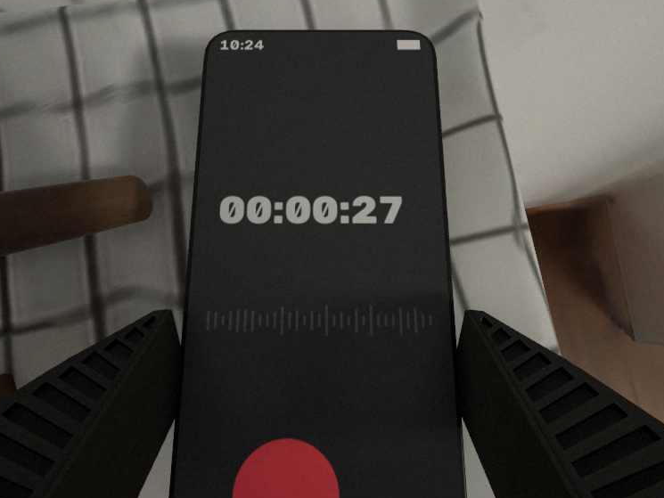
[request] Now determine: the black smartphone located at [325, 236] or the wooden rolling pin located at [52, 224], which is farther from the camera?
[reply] The wooden rolling pin
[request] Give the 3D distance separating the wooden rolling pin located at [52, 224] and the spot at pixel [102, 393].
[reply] 9.1 cm
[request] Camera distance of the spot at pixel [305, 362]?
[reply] 9.3 cm
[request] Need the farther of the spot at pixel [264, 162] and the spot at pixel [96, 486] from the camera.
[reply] The spot at pixel [264, 162]
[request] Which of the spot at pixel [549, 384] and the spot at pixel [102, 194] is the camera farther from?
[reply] The spot at pixel [102, 194]
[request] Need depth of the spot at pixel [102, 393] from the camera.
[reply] 6.8 cm
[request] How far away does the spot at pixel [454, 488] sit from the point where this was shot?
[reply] 8.8 cm
